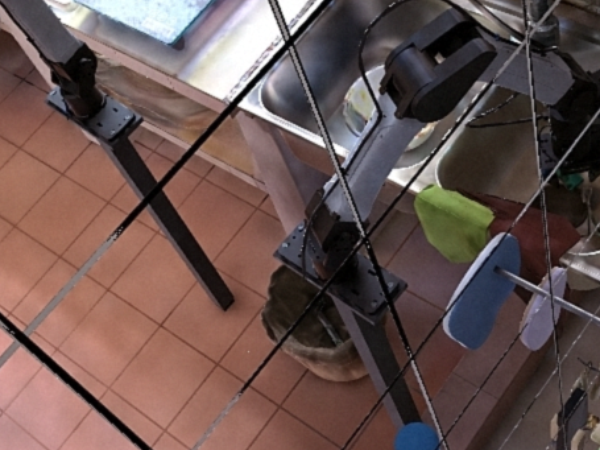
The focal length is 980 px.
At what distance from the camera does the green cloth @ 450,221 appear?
1.53 m
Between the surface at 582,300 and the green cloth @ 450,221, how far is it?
0.83 m
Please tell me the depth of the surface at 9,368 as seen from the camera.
2.54 m
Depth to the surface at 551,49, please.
1.32 m
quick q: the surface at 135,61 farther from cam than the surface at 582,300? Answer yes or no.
no
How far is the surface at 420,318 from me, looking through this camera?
2.31 m
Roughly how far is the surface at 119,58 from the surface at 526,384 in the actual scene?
1.12 m
